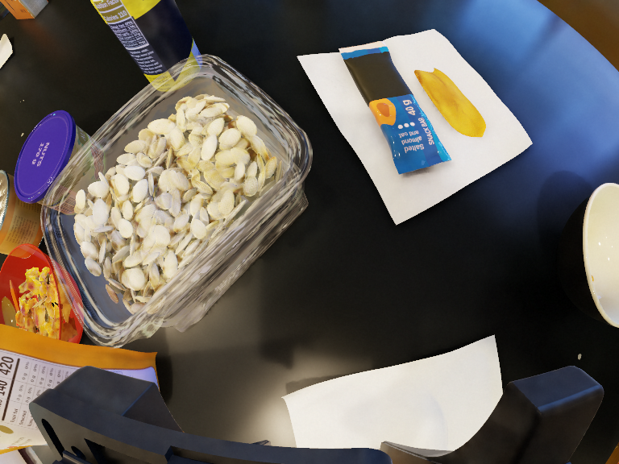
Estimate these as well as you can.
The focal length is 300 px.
range to the spot at (292, 348) ... 0.203 metres.
closest between the snack packet near (380, 76) and the spot at (259, 50) ... The snack packet near (380, 76).
range to the spot at (603, 175) ... 0.217 metres.
depth of the spot at (405, 97) ... 0.224 metres.
